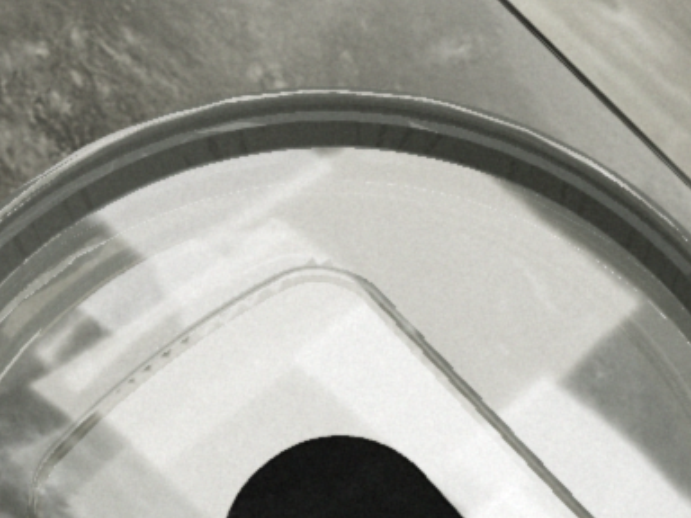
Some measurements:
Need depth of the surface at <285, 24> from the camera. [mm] I'd say 226 mm.
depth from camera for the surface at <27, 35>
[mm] That's 226 mm.
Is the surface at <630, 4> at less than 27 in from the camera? no
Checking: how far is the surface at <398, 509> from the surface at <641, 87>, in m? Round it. About 1.04 m, straight-line.
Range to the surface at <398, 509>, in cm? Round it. I'd say 12 cm.
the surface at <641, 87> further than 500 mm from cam yes
